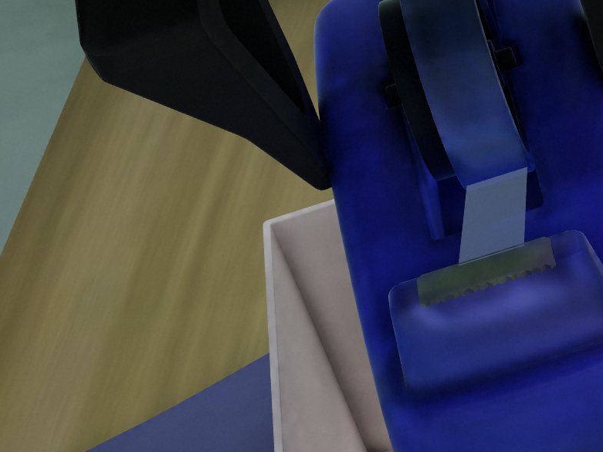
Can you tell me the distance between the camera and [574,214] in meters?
0.507

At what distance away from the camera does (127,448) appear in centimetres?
69.8

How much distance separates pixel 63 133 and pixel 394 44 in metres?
0.339

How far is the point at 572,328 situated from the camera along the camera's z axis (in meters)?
0.484

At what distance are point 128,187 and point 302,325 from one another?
7.55 inches

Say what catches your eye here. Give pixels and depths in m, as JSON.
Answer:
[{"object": "tape roll", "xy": [457, 123], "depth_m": 0.513}]

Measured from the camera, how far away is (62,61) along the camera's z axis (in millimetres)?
990

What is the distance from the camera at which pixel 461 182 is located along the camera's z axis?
524 millimetres

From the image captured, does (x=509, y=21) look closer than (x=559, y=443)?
No

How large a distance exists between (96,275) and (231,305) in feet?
0.166

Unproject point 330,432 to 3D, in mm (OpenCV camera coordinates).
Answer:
(6, 44, 617)

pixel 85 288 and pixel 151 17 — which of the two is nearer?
pixel 151 17

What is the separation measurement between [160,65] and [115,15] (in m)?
0.011

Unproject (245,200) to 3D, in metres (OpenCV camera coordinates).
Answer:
(-0.015, -0.007, 0.779)

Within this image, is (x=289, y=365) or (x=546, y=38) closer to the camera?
(x=546, y=38)

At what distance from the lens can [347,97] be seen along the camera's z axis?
53.5 centimetres

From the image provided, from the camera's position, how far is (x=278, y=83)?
53.0 centimetres

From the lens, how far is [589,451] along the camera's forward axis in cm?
48.7
